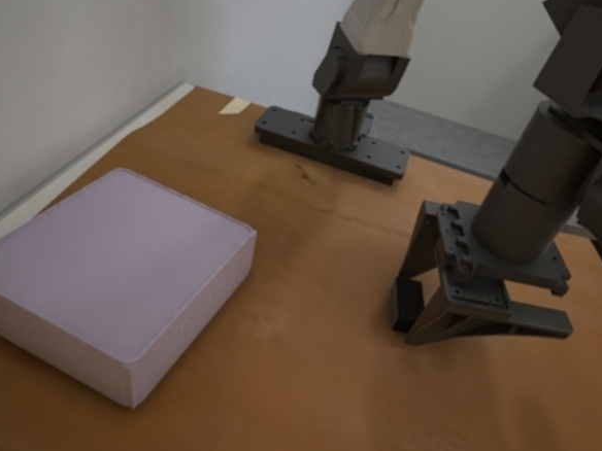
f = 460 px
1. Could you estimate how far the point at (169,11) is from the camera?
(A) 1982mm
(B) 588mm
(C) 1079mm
(B) 588mm
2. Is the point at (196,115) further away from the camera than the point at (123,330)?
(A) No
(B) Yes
(B) Yes
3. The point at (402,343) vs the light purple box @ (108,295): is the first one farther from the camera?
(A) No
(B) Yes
(B) Yes
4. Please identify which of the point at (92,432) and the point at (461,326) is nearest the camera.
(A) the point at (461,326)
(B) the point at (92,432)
(B) the point at (92,432)
